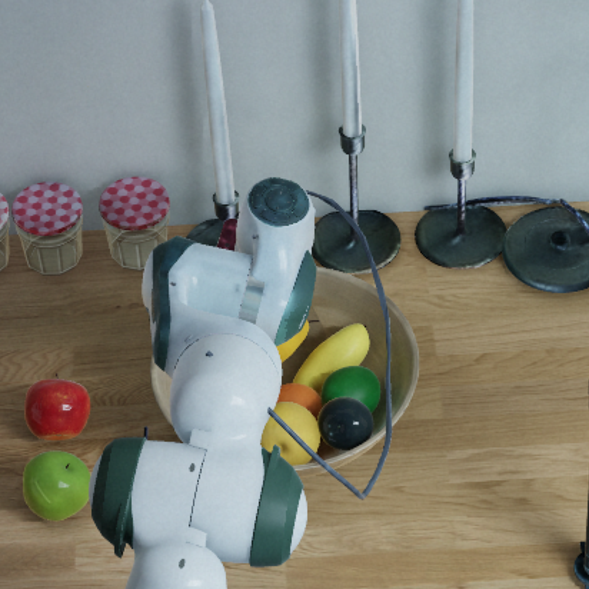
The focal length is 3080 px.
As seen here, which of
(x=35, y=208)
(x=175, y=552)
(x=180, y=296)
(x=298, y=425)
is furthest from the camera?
(x=35, y=208)

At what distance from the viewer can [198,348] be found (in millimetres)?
3144

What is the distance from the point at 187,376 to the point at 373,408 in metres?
0.60

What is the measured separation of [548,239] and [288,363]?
0.39 metres

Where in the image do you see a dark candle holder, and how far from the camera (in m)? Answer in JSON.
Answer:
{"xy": [379, 230], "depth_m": 3.940}

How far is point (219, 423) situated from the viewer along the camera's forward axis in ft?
10.09

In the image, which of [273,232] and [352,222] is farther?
[352,222]

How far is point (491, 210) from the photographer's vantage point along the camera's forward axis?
12.987ft

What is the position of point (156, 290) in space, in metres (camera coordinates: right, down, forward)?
(-0.149, -0.004, 3.328)

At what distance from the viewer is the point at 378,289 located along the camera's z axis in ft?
11.69

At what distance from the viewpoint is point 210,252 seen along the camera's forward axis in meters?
3.40

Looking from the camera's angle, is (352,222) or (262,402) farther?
(352,222)

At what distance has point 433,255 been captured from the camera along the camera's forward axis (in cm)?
390.8

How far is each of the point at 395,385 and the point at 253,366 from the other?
0.57 meters

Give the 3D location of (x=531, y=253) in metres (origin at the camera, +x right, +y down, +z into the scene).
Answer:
(0.299, -0.051, 3.885)

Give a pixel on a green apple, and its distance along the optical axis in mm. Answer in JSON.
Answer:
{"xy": [46, 481], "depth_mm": 3586}

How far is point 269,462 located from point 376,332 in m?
0.67

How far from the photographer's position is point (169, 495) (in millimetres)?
3039

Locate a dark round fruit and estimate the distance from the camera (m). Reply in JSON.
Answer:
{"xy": [348, 421], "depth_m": 3.574}

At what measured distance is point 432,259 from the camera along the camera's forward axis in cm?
390.4
